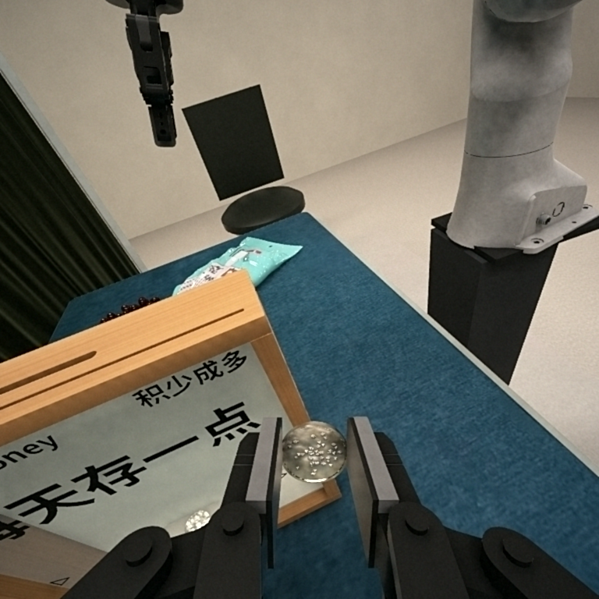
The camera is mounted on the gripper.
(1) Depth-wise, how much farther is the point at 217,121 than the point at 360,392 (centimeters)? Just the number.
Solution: 114.0
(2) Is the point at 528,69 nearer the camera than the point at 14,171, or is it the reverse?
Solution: point at 528,69
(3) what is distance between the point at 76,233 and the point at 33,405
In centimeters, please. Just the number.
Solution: 88.8
